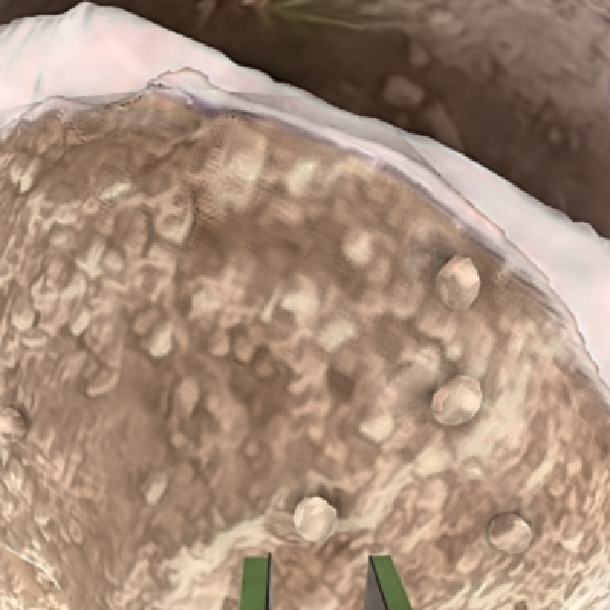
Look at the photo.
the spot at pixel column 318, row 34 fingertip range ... 20.5 centimeters.
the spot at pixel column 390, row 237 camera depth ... 14.7 centimeters.
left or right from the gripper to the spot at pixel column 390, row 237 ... Right.
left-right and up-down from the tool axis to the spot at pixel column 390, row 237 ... Right by 2.8 centimeters and up by 10.8 centimeters.
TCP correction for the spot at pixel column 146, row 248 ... Left by 6.6 centimeters and up by 10.6 centimeters.
